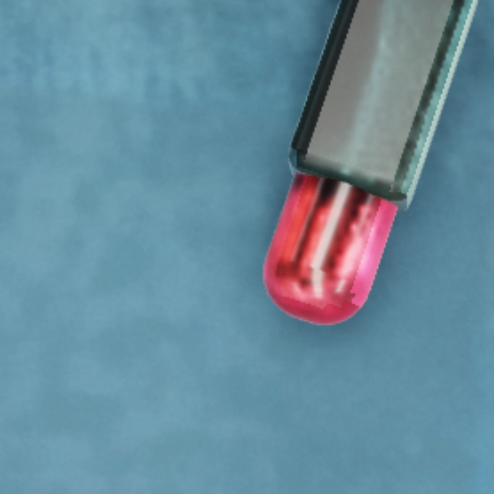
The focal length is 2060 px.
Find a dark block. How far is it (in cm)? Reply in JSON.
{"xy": [375, 55], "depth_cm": 56.8}
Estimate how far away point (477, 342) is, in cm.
58.9
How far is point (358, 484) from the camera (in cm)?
58.4
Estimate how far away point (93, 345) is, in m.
0.596
